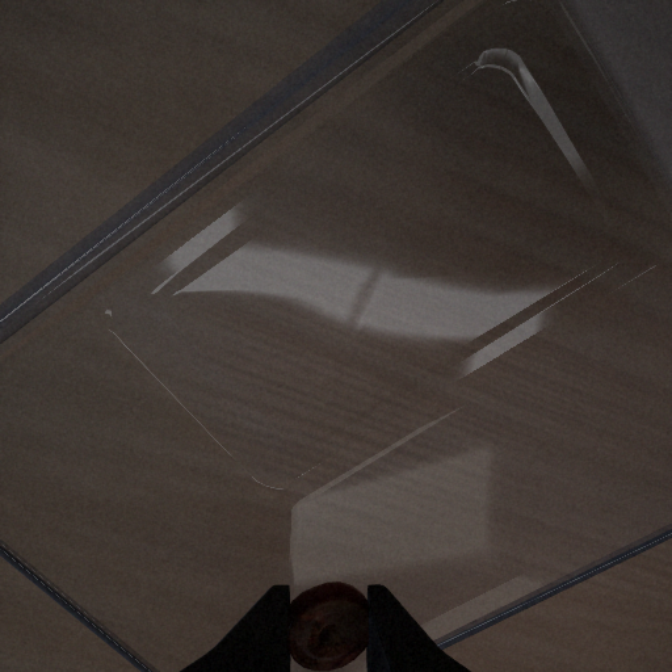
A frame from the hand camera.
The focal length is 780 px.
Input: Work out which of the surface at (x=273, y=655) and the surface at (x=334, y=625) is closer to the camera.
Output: the surface at (x=273, y=655)
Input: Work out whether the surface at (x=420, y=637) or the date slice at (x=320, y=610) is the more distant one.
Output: the date slice at (x=320, y=610)
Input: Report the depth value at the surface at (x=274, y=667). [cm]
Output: 10.8 cm
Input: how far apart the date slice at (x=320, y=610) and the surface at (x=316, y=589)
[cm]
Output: 0.3 cm
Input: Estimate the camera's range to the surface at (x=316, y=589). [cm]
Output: 12.7 cm
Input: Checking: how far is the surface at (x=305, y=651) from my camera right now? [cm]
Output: 12.7 cm
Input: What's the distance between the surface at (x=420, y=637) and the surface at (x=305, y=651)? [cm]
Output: 3.0 cm
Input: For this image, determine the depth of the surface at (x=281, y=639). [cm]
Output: 11.5 cm
